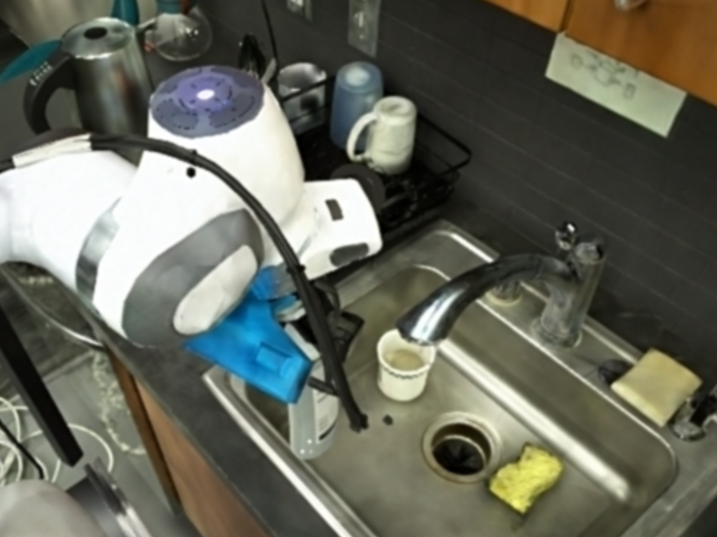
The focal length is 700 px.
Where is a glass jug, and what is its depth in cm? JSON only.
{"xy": [177, 40], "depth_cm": 143.3}
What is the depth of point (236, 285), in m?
0.456
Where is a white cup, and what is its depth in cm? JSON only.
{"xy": [387, 141], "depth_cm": 110.1}
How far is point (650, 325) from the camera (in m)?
1.001
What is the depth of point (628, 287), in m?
1.010
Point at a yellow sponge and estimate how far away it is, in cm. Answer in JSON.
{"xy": [526, 478], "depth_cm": 97.9}
